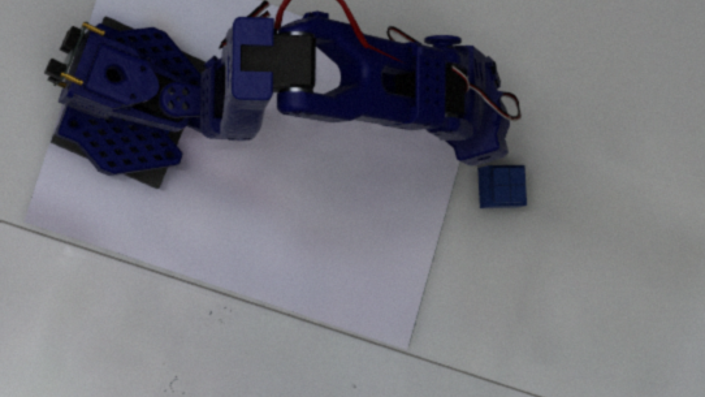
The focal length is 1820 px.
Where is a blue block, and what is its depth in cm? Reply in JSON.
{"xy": [500, 194], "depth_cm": 136.7}
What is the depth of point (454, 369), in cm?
137.0
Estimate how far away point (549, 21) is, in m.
1.422
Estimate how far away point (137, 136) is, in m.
1.283
